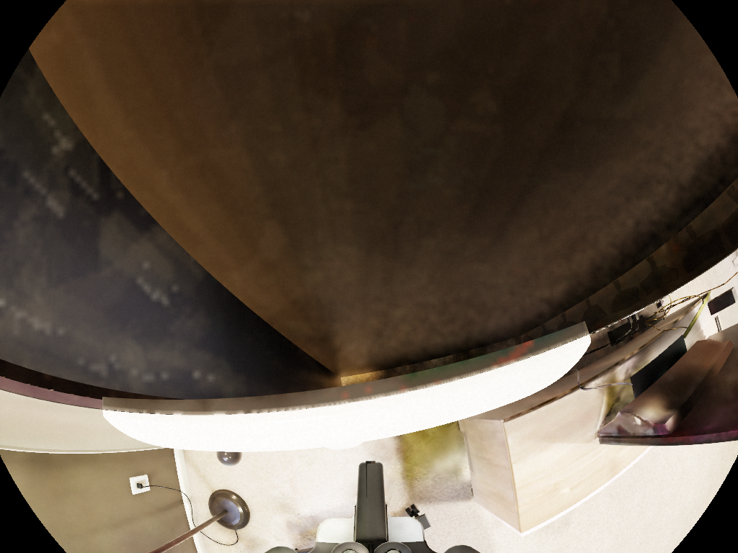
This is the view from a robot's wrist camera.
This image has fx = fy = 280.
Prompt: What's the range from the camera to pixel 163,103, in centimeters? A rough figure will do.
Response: 8

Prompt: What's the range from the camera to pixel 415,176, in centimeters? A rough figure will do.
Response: 16

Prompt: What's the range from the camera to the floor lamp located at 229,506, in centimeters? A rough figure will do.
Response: 86

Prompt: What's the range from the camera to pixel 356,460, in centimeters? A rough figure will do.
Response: 101

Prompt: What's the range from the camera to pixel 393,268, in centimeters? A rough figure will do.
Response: 27

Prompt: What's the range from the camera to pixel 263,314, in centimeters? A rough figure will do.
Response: 32

